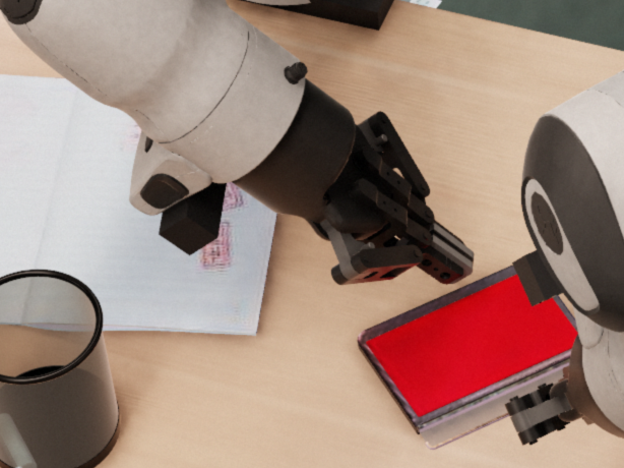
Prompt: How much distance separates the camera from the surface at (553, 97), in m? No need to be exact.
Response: It's 2.1 m away.

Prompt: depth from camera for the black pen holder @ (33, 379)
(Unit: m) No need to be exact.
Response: Around 1.8 m.

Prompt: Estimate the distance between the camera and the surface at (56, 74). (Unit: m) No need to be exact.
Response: Looks like 2.1 m.

